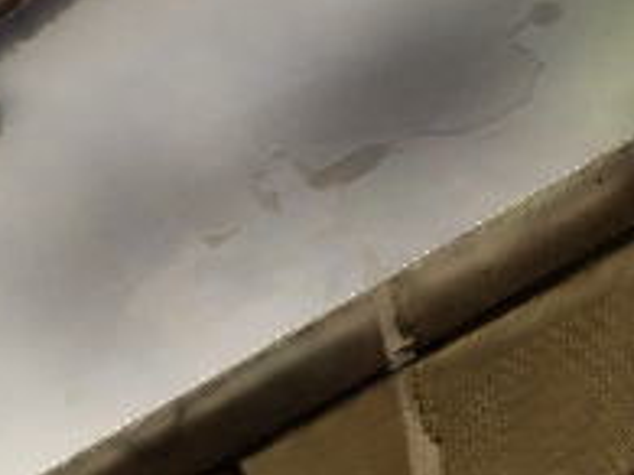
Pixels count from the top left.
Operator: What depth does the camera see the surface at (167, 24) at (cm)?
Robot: 70.5
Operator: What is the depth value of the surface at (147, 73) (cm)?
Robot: 69.0
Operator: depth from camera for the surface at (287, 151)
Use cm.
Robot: 64.9
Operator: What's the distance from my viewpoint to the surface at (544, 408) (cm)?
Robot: 69.5
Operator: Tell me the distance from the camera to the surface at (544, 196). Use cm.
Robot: 61.6
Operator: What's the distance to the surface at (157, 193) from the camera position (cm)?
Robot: 65.0
